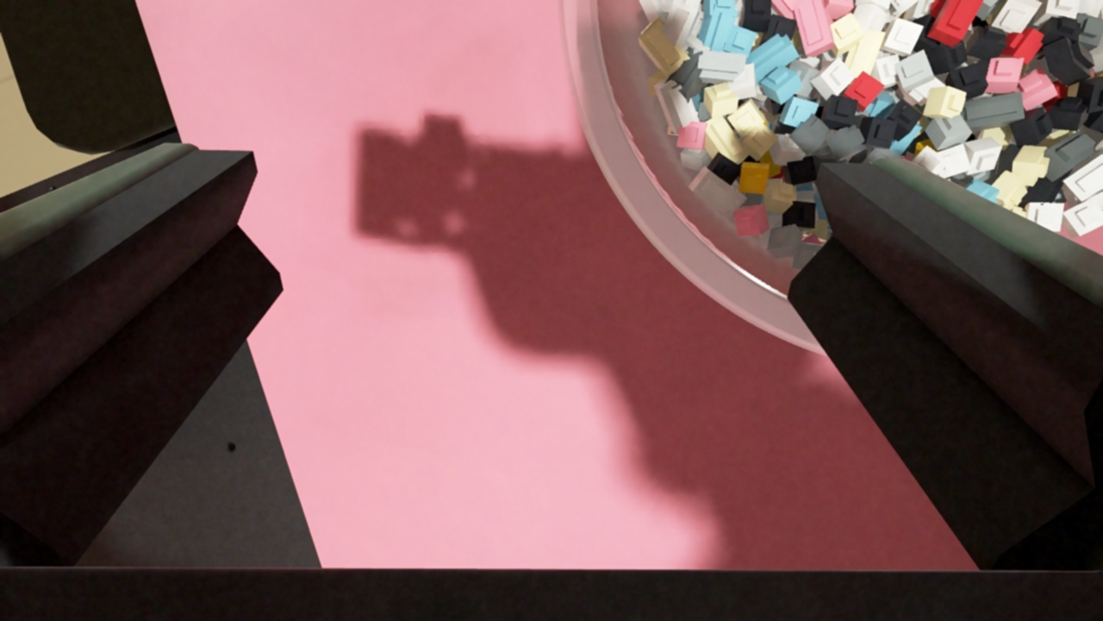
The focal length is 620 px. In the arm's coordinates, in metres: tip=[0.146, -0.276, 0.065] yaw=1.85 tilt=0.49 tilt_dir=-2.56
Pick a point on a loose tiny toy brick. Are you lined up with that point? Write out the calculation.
Loose tiny toy brick: at (962, 17)
Spot straight below the gripper: (586, 235)
Gap right in the image: about 0.091 m
Gap up in the image: about 0.049 m
Image right, in the arm's axes = (cos(yaw), sin(yaw)) = (cos(1.85), sin(1.85)) = (-0.276, 0.961)
Image up, in the arm's axes = (-sin(yaw), cos(yaw)) = (-0.961, -0.276)
Move = gap right * image right + gap up * image up = 0.091 * (-0.276, 0.961) + 0.049 * (-0.961, -0.276) = (-0.072, 0.074) m
Target = tip + move = (0.146, -0.276) + (-0.072, 0.074) = (0.074, -0.202) m
Distance to move = sqrt((-0.072)^2 + 0.074^2) = 0.103 m
Lined up (within 0.02 m)? 0.103 >= 0.02, so no
